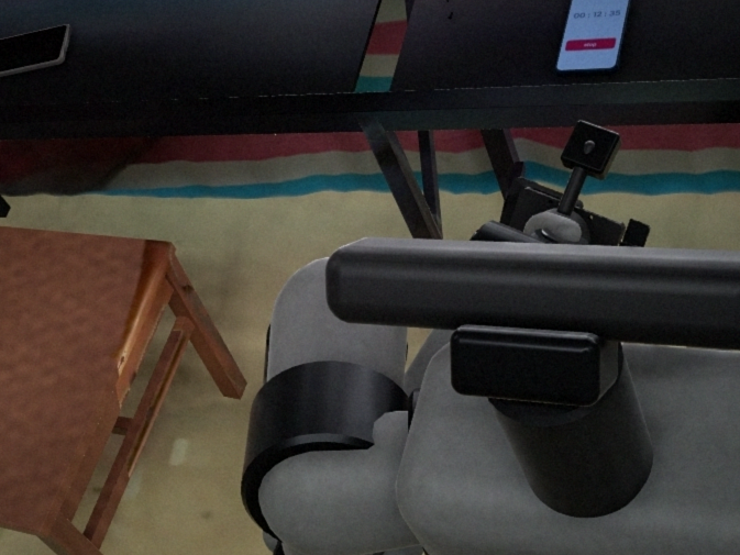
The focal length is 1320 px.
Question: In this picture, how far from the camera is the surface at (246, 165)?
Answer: 254 centimeters

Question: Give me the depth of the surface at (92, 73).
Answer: 189 centimeters

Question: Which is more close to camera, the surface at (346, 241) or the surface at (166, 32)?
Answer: the surface at (166, 32)

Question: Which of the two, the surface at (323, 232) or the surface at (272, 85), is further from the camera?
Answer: the surface at (323, 232)

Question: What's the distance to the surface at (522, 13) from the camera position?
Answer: 169 centimeters

